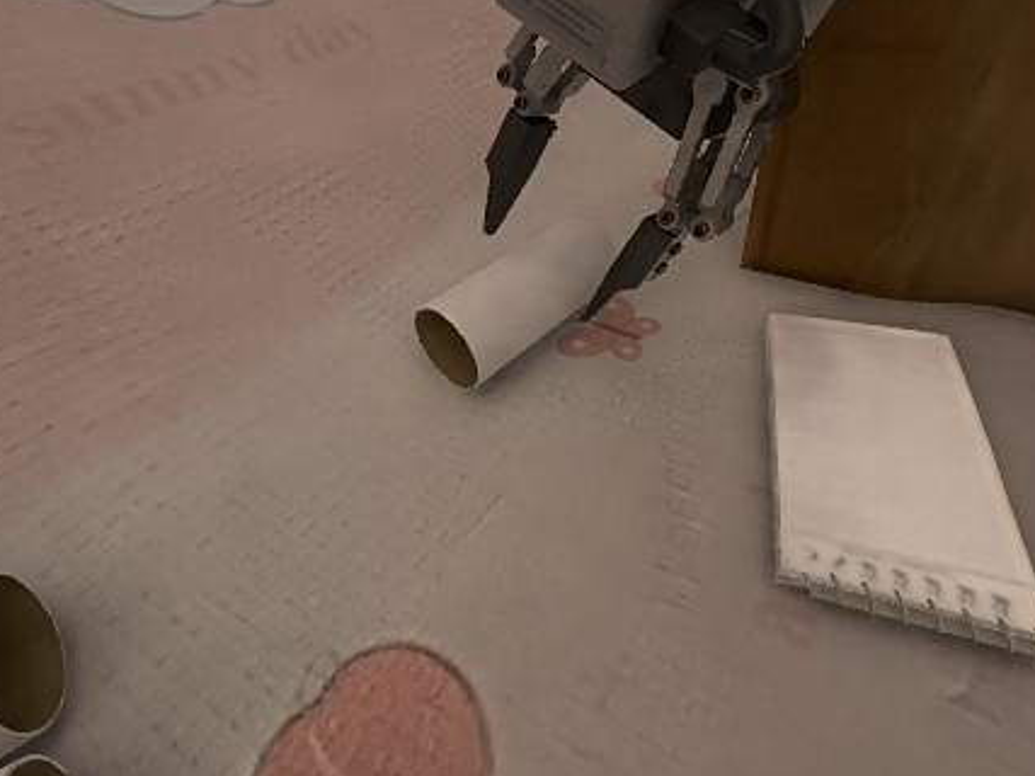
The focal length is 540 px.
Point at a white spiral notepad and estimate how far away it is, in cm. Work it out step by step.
Position in the image: (900, 537)
Edge pixels: (773, 492), (1000, 482)
Size in the image = √((1000 - 773)² + (492 - 482)²) = 227 px
Physical size ≈ 7.6 cm
Depth = focal length × physical size / size in the image = 540 × 7.6 / 227 = 18.1 cm
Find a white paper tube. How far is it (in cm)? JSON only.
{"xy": [461, 323], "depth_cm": 22.4}
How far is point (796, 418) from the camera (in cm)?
21.0
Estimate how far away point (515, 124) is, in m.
0.22
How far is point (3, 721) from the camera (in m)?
0.15
